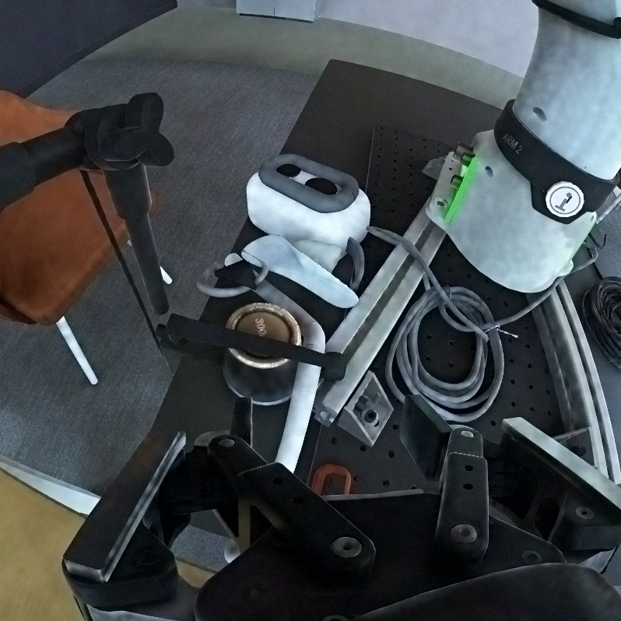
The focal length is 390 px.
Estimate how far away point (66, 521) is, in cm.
36.4
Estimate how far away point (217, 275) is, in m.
0.354
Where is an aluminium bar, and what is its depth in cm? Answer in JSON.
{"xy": [586, 408], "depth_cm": 27.8}
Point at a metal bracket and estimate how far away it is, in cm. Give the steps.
Location: (372, 410)
Edges: (352, 435), (382, 389)
Span in pixels = √((382 − 352)² + (435 − 389)²) = 55 px
Physical span ≈ 4.5 cm
Depth = focal length × physical span / span in pixels = 390 × 4.5 / 55 = 31.9 cm
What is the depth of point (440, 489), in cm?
9.7
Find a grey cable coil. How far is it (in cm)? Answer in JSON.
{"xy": [461, 296], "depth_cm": 36.1}
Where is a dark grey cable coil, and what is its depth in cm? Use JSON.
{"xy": [619, 361], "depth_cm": 35.8}
